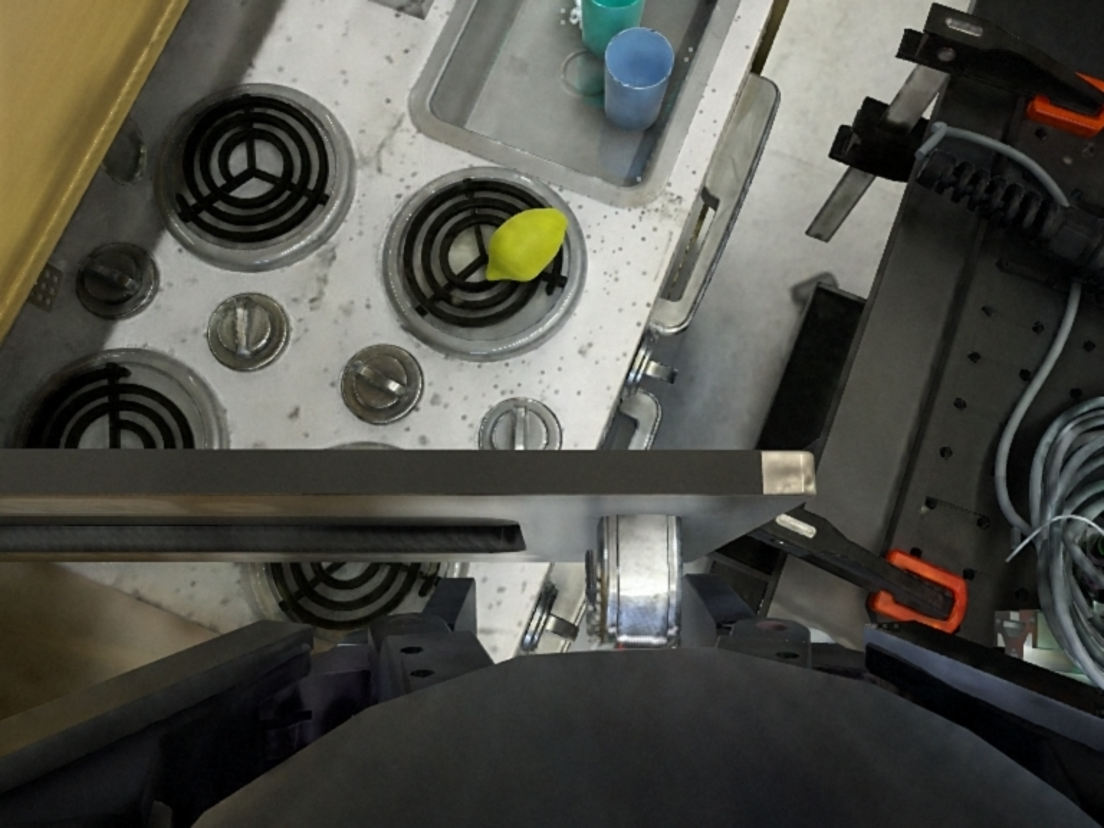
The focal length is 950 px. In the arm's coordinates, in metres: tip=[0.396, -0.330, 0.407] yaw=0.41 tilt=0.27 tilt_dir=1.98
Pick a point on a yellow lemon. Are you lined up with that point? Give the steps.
Yellow lemon: pixel (516, 249)
Going straight down, the gripper lands at: (560, 634)
Gap right in the image ≈ -0.027 m
Gap up in the image ≈ 0.228 m
Image right, in the arm's axes = (cos(yaw), sin(yaw)) = (cos(0.41), sin(0.41)) = (0.917, 0.399)
Image up, in the arm's axes = (-sin(yaw), cos(yaw)) = (-0.399, 0.917)
Move = gap right × image right + gap up × image up = -0.027 × (0.917, 0.399) + 0.228 × (-0.399, 0.917) = (-0.116, 0.198) m
Goal = tip + move = (0.396, -0.330) + (-0.116, 0.198) = (0.280, -0.132) m
Length of the move = √((-0.116)² + 0.198²) = 0.229 m
Lined up (within 0.02 m)? 0.229 ≥ 0.02, so no
